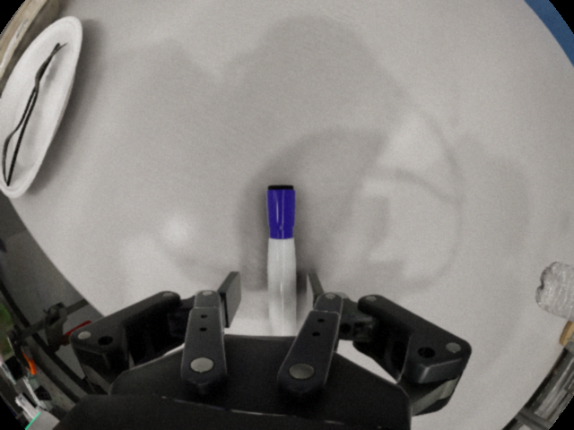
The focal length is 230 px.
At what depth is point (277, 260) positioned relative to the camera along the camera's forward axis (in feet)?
0.461

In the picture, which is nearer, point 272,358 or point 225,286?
point 272,358

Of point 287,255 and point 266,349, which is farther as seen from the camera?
point 287,255

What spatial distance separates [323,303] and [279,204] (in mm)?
64

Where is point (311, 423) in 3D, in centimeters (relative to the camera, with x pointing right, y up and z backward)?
(0.3, -2.3, -1.8)

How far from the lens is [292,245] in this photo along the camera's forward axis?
0.144 m

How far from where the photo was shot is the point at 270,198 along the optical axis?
0.140 metres

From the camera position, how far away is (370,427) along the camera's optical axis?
1.9 cm

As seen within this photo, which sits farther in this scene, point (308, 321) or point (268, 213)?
point (268, 213)

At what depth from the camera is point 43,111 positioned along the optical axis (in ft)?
0.471

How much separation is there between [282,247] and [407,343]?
0.296 feet

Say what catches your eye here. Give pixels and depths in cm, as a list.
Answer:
- white marker [280, 250]: 14.0 cm

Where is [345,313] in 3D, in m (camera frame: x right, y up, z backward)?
(0.026, -0.044, -0.097)

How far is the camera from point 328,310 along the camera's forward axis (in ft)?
0.293

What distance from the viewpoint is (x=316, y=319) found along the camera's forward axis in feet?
0.246

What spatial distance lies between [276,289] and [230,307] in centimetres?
3.3

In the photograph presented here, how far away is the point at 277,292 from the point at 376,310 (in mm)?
70

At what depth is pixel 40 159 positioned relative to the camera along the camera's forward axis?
12.4cm
